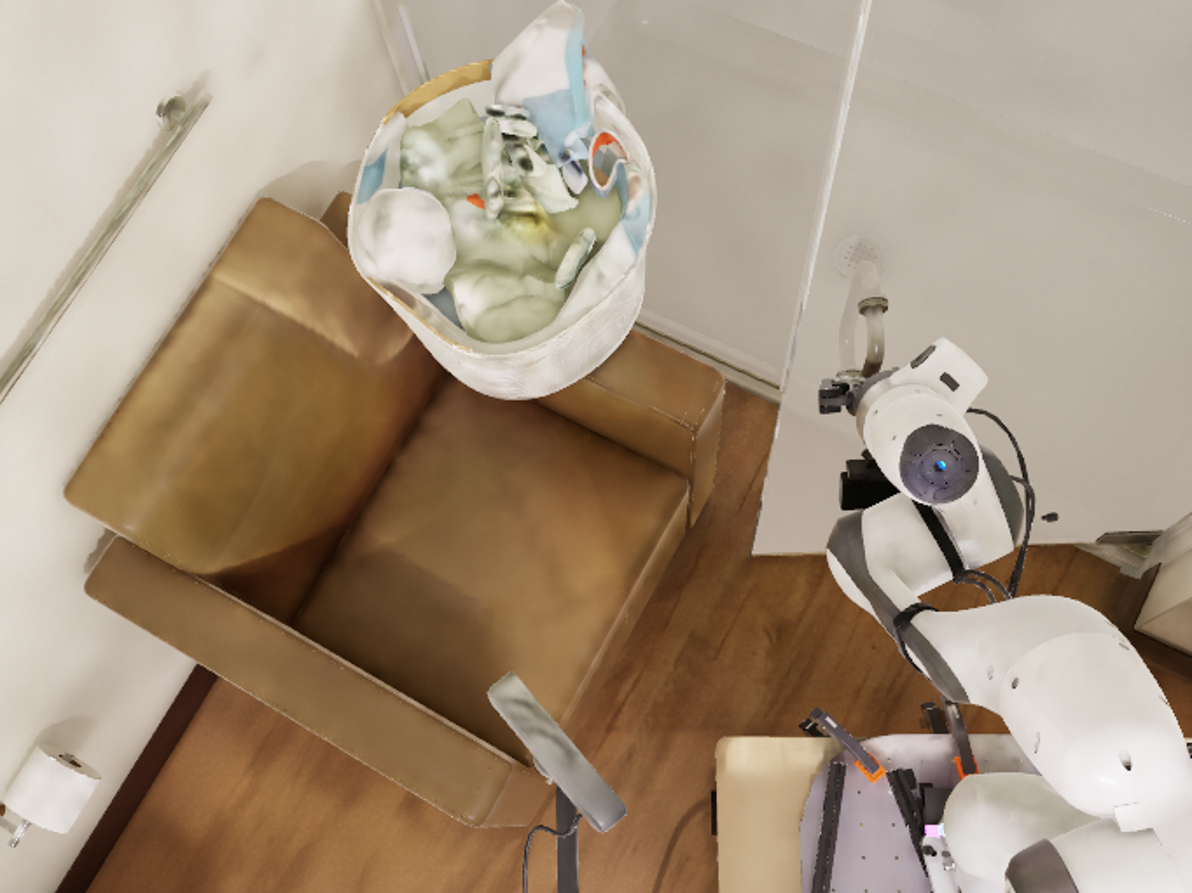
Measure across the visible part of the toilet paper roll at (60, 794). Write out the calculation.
True size ≈ 11.5 cm
Opposite edges: (21, 770), (82, 808)
Size in the image = √((82 - 21)² + (808 - 770)²) = 72 px
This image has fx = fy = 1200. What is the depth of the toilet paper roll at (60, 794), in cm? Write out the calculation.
Distance from the camera = focal length · true size / size in the image = 1200 · 11.5 / 72 = 191.7 cm
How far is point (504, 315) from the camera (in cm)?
156.2
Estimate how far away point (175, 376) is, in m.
1.748
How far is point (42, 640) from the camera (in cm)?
187.5
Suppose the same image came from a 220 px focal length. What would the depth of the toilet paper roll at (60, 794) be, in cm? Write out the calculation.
Distance from the camera = focal length · true size / size in the image = 220 · 11.5 / 72 = 35.1 cm
